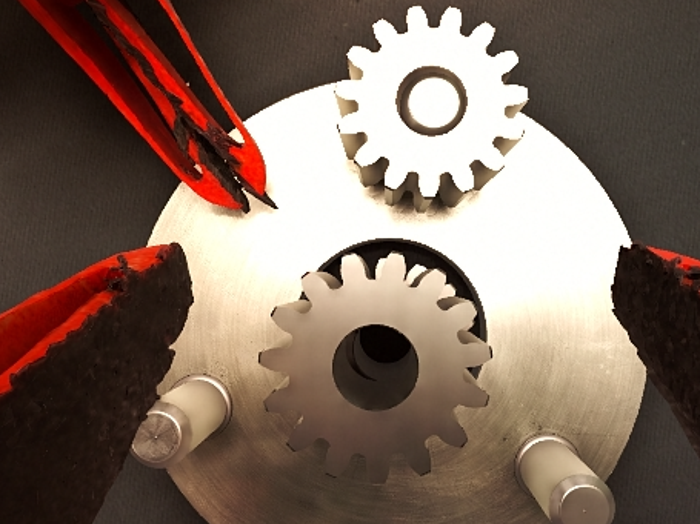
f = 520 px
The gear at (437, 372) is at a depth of 9.2 cm.
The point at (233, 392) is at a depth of 13.8 cm.
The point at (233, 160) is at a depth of 12.3 cm.
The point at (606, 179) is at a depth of 14.0 cm.
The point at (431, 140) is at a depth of 11.1 cm.
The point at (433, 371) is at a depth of 9.2 cm.
